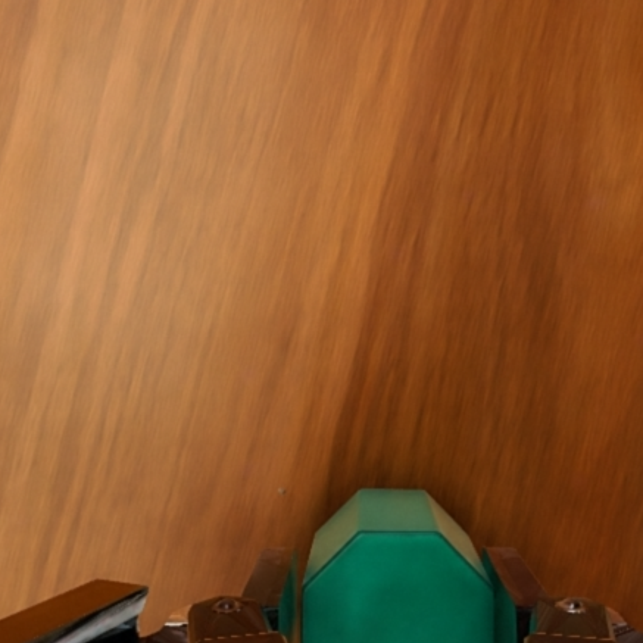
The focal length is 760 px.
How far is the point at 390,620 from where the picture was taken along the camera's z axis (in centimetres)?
14.4

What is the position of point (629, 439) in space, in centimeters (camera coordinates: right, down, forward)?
(7.5, 2.9, 18.1)

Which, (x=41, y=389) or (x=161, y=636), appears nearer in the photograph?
(x=161, y=636)

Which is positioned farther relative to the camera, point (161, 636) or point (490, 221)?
point (490, 221)

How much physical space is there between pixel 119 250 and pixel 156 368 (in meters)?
0.031

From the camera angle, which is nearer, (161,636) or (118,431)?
(161,636)

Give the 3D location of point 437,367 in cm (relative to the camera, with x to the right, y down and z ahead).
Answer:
(2.9, 1.1, 18.5)

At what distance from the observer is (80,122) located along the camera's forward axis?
0.627ft

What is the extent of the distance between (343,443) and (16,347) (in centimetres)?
8.4

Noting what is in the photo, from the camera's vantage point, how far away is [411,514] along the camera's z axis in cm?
15.8

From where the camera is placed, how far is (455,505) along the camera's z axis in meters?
0.184

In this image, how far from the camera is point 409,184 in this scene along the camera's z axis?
0.186 meters

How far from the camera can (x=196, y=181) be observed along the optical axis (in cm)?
18.9

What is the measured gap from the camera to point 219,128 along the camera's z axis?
0.189 metres

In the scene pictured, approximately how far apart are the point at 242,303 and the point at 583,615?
4.22 inches

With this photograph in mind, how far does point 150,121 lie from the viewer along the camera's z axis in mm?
190

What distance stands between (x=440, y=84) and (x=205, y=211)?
0.066 m
